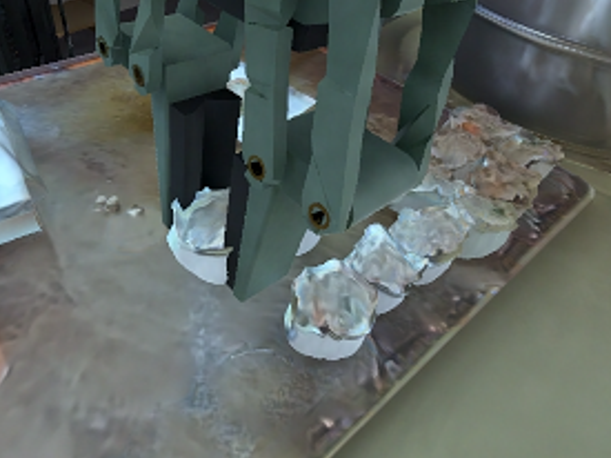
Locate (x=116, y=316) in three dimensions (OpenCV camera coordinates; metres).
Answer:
(-0.076, 0.035, 0.172)

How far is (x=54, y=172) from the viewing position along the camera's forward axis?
0.23m

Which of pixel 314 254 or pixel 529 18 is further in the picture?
pixel 529 18

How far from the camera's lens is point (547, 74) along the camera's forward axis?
0.33 meters

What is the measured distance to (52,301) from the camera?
171mm

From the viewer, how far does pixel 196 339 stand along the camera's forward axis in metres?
0.17

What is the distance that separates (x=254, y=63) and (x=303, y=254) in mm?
132

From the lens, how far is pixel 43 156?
232mm

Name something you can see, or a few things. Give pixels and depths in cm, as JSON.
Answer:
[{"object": "dumpling", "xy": [198, 254], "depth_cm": 14.0}]

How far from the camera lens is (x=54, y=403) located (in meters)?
0.14

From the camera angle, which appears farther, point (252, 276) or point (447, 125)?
point (447, 125)

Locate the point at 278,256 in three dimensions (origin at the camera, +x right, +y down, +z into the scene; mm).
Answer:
(-9, 9, 140)

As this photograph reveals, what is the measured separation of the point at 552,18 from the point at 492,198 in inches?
5.75

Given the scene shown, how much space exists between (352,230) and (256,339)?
0.269 feet

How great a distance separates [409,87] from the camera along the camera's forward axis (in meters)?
0.10

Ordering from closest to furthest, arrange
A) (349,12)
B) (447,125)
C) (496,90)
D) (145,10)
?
(349,12)
(145,10)
(447,125)
(496,90)

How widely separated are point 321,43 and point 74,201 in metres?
0.17

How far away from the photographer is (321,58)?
0.37 m
